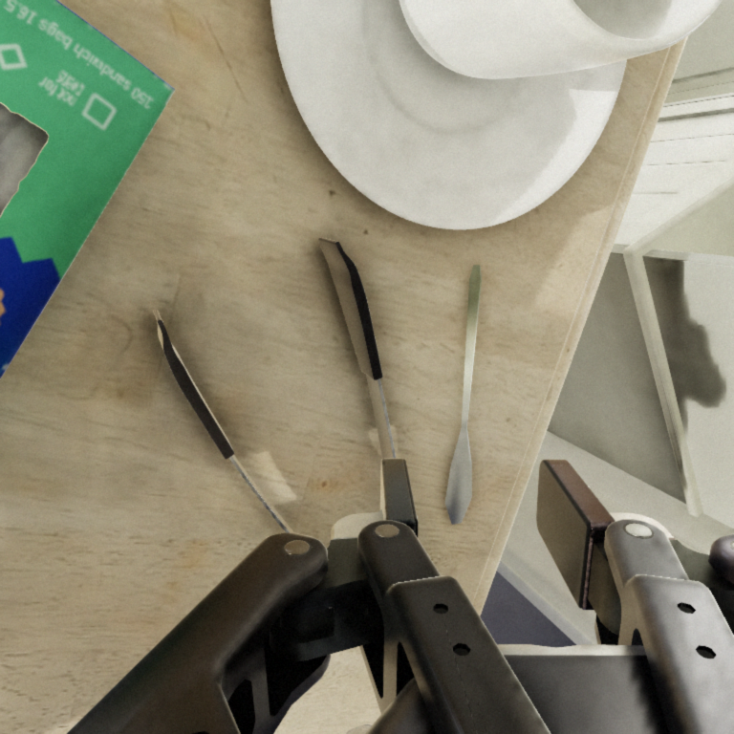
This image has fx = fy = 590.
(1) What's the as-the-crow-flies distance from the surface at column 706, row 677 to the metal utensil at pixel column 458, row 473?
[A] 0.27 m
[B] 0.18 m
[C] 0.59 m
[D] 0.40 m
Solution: [A]
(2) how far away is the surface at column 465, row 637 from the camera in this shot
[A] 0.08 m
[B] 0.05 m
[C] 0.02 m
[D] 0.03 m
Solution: [A]
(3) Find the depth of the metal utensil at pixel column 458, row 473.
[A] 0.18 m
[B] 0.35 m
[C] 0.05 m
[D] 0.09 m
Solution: [B]
